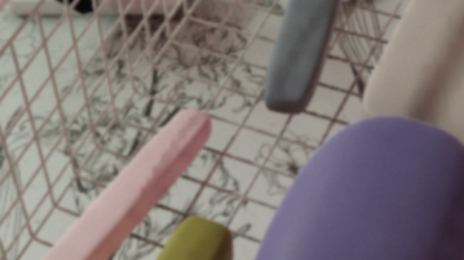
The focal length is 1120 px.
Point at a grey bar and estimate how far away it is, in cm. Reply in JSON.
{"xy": [290, 88], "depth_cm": 34.8}
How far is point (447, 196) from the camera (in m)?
0.285
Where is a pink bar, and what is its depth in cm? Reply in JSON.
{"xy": [188, 133], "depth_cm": 34.1}
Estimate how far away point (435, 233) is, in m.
0.278
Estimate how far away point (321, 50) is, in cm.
35.8
